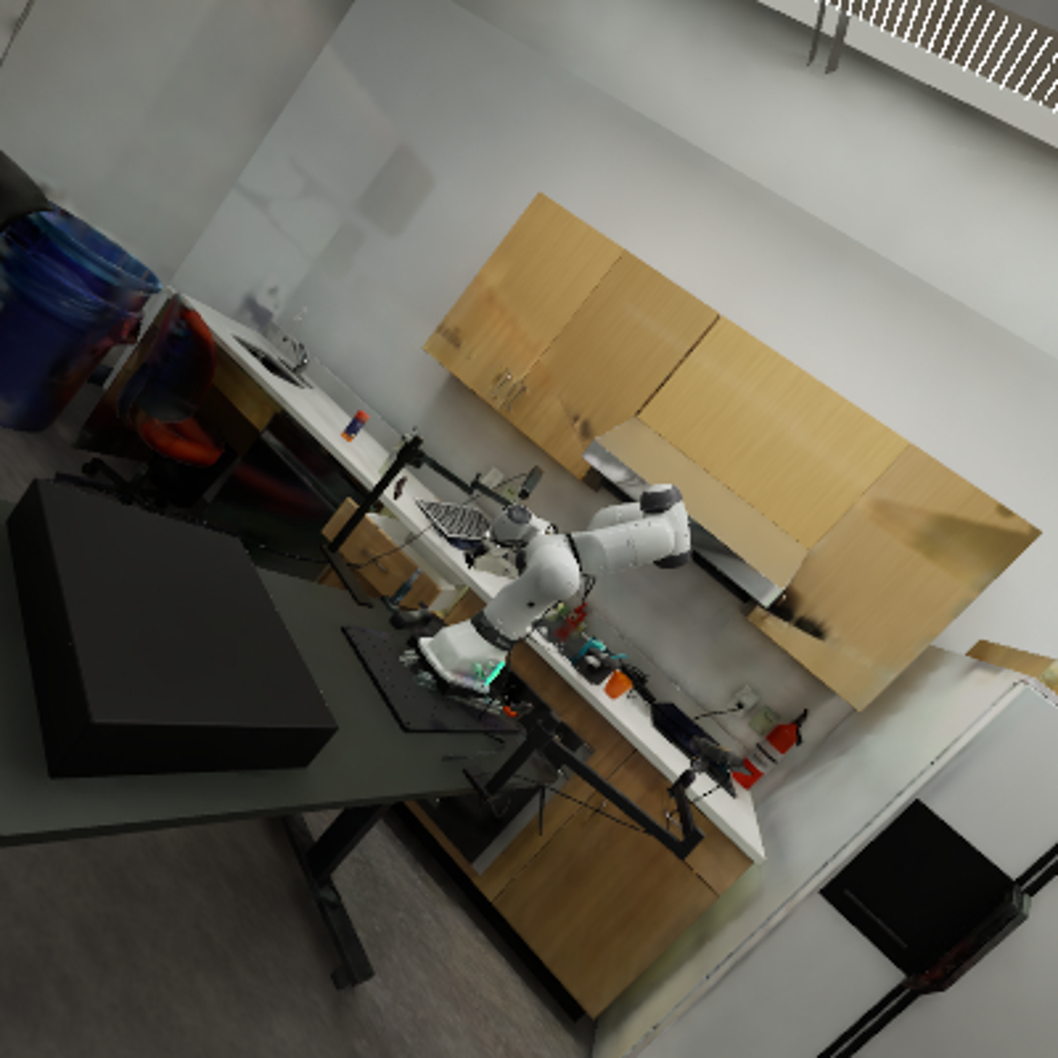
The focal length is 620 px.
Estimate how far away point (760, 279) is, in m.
2.513
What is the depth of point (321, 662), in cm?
123.4
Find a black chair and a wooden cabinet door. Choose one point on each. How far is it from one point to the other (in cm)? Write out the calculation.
Black chair: at (9, 207), depth ≈ 209.3 cm
Wooden cabinet door: at (628, 310), depth ≈ 232.2 cm
Difference in the image plane ≈ 215.1 cm
Depth difference = 232.2 - 209.3 = 22.9 cm
Straight-line distance = sqrt(difference in the image plane^2 + depth difference^2) = sqrt(215.1^2 + 22.9^2) = 216.3 cm
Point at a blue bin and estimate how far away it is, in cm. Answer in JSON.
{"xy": [48, 310], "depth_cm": 244.1}
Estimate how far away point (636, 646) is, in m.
2.580
